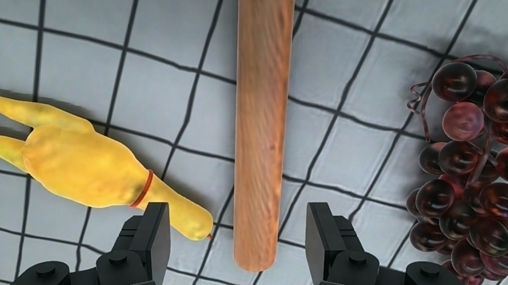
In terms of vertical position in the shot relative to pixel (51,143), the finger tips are further down.
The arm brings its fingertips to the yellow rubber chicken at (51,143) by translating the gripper 93mm to the left, 7mm up and 79mm forward.
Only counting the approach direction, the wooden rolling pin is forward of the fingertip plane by 75mm.
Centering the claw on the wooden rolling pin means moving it 14mm to the right and 14mm up.
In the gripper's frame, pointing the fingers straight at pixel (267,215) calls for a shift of 16mm to the right and 38mm down.
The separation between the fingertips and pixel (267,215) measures 97mm.
